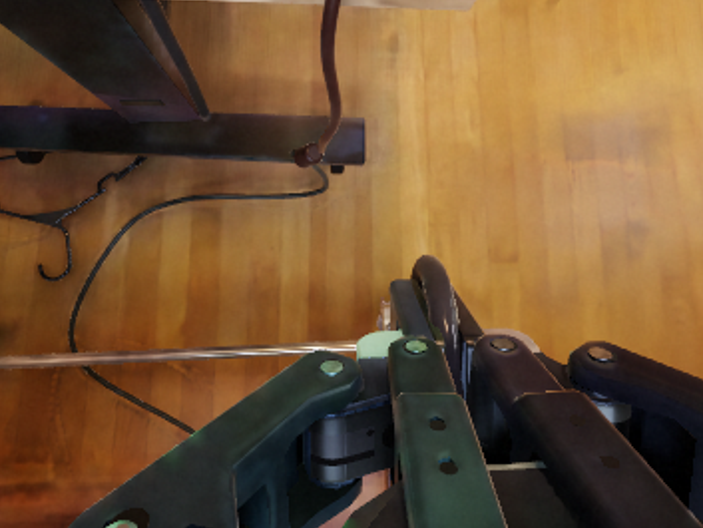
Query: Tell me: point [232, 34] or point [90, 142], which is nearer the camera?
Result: point [90, 142]
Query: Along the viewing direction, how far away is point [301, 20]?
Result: 99.7 cm
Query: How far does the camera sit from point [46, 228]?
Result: 97.7 cm
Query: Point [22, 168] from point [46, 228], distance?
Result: 11.8 cm
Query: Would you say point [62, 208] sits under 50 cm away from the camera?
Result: nope
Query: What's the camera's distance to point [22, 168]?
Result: 97.0 cm
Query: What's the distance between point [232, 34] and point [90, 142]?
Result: 33.6 cm
